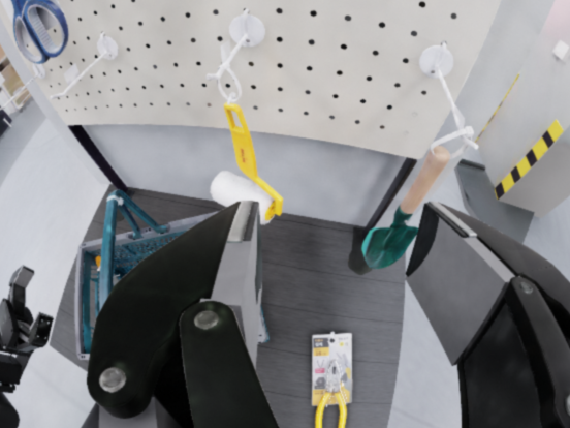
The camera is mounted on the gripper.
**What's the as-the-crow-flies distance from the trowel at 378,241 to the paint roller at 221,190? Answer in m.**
0.195 m

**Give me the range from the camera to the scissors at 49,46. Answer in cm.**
11.7 cm

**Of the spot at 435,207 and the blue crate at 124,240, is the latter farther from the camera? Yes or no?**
yes

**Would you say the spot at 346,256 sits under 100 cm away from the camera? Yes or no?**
yes

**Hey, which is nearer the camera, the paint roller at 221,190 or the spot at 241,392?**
the spot at 241,392

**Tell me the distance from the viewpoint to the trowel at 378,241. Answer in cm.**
29.2 cm

